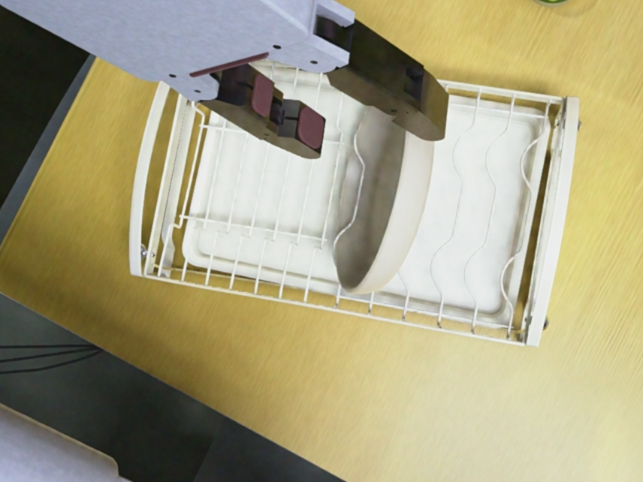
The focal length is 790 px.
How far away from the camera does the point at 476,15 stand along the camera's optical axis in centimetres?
89.7

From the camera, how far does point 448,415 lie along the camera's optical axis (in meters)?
0.864

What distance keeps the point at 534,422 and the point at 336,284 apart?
259 mm

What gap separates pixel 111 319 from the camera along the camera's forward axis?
934 mm

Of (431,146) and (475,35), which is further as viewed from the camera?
(475,35)

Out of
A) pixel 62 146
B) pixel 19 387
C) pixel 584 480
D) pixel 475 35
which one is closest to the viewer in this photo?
pixel 584 480

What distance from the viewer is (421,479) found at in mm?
863

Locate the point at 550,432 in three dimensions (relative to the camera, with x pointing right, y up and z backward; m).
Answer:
(0.245, -0.204, -0.846)

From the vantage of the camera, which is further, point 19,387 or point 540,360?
point 19,387

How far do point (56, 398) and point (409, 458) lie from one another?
1.086 meters

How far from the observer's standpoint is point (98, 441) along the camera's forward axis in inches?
66.63

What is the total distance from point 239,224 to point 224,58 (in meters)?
0.418

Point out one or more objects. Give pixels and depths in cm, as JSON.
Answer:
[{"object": "white dish rack", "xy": [535, 313], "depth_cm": 74.6}]

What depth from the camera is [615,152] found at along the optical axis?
86.1 centimetres

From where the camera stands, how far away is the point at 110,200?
946 millimetres

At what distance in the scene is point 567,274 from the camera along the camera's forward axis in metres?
0.857

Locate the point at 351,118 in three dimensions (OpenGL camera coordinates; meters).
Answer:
(0.033, 0.139, -0.895)

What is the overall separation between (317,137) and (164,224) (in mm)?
317
